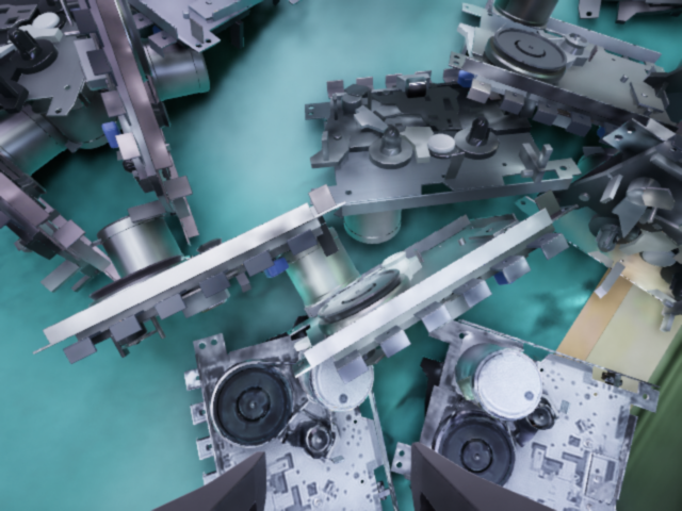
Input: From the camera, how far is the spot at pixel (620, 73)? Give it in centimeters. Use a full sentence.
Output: In this image, the depth of the spot at pixel (620, 73) is roughly 23.3 centimeters.
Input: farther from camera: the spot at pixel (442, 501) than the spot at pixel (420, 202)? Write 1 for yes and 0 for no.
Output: 0
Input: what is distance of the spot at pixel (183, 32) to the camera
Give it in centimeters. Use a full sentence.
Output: From where the picture was taken, the spot at pixel (183, 32) is about 20.5 centimeters away.
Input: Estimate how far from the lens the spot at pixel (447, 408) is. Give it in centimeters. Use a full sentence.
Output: From where the picture was taken, the spot at pixel (447, 408) is about 21.8 centimeters away.
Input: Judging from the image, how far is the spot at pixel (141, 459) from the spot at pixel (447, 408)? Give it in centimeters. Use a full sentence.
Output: The distance separating the spot at pixel (141, 459) and the spot at pixel (447, 408) is roughly 16.4 centimeters.
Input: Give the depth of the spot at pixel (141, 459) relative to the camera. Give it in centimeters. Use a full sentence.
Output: The depth at the spot at pixel (141, 459) is 22.4 centimeters.
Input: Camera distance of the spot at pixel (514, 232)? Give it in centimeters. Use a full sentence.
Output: Measured from the camera, the spot at pixel (514, 232) is 15.5 centimeters away.
